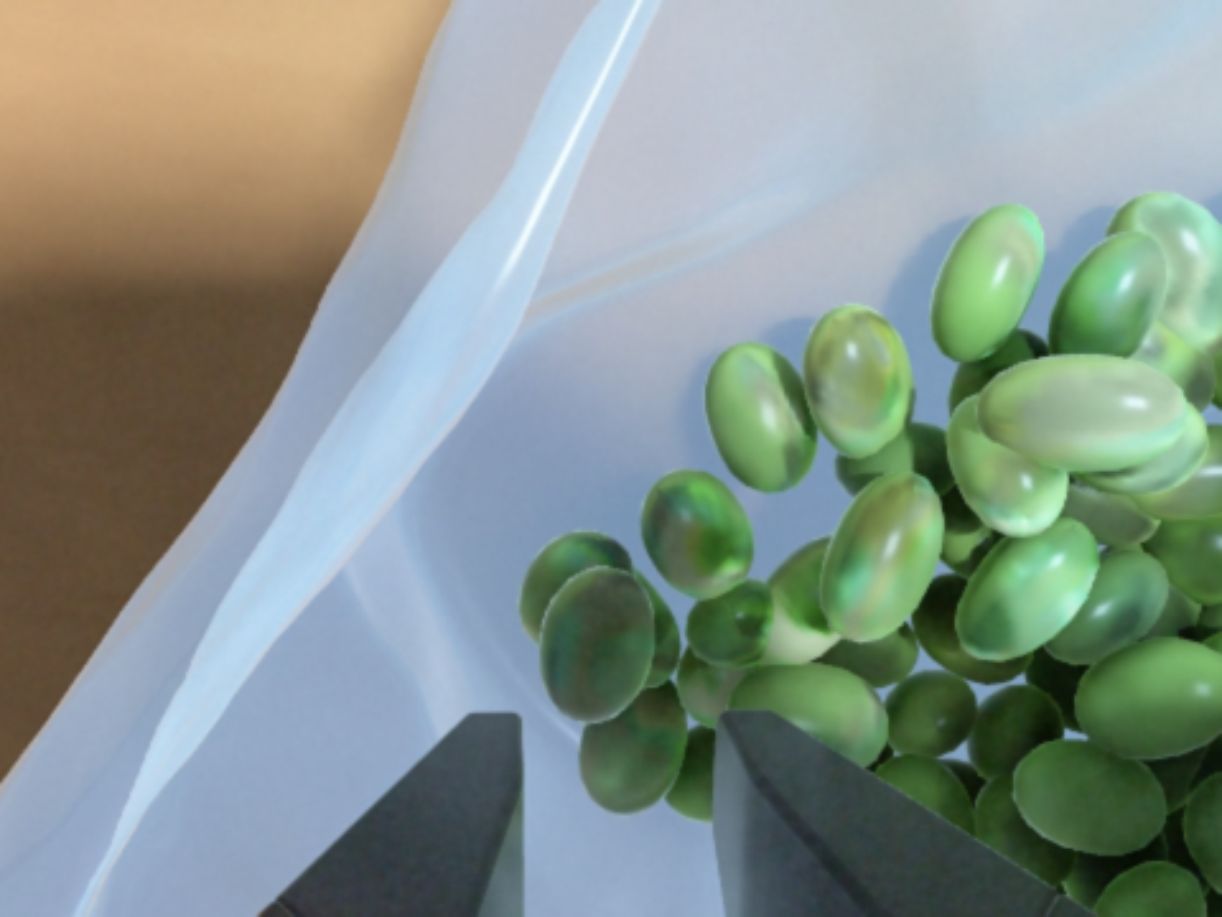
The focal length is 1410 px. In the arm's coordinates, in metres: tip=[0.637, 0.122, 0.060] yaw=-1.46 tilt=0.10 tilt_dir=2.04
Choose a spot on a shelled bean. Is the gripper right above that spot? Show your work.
Shelled bean: pixel (574, 640)
Spot straight below the gripper: (620, 674)
Error right in the picture ≈ -0.005 m
Error up in the picture ≈ 0.004 m
Picture right, in the arm's axes = (cos(yaw), sin(yaw)) = (cos(-1.46), sin(-1.46)) = (0.111, -0.994)
Picture up, in the arm's axes = (-sin(yaw), cos(yaw)) = (0.994, 0.111)
Move = error right × picture right + error up × picture up = -0.005 × (0.111, -0.994) + 0.004 × (0.994, 0.111) = (0.003, 0.005) m
Goal = tip + move = (0.637, 0.122) + (0.003, 0.005) = (0.640, 0.127) m
Length of the move = √(0.003² + 0.005²) = 0.006 m
Lined up (within 0.02 m)? 0.006 < 0.02, so yes
